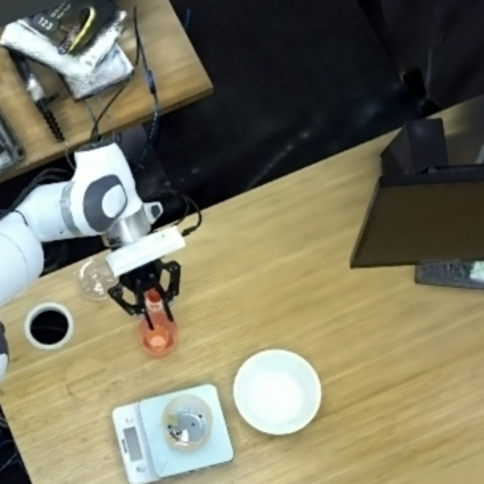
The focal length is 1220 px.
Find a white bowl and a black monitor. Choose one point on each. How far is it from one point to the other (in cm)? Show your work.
White bowl: at (275, 393), depth ≈ 226.4 cm
Black monitor: at (405, 227), depth ≈ 204.3 cm
Offset across the image ≈ 34.9 cm
Depth offset = 226.4 - 204.3 = 22.1 cm
Distance = √(offset across the image² + depth offset²) = √(34.9² + 22.1²) = 41.3 cm
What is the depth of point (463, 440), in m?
2.219
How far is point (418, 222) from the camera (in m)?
2.024
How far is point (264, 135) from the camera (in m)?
3.254
